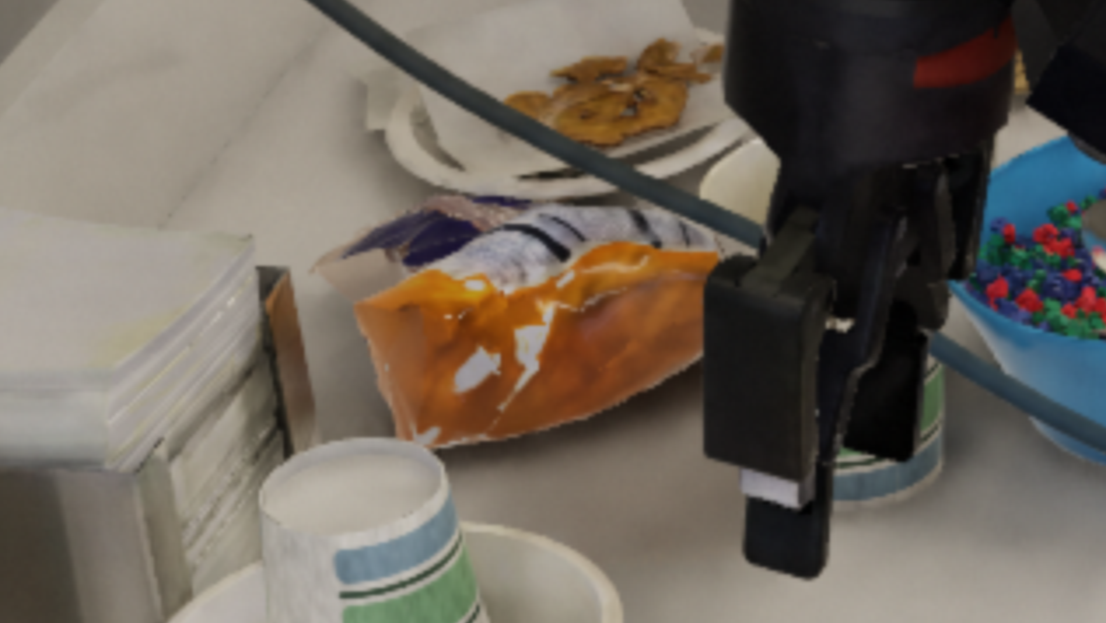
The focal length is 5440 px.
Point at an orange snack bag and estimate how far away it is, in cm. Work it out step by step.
Position in the image: (565, 334)
Endpoints: (510, 220), (585, 415)
Span in pixels = sqrt((585 - 510)**2 + (415 - 220)**2) = 209 px
Physical span ~ 7.4 cm
Distance = focal length * physical span / span in pixels = 5440 * 7.4 / 209 = 192.6 cm
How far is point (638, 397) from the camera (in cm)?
197.4
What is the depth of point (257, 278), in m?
1.841
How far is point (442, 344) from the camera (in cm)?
191.4
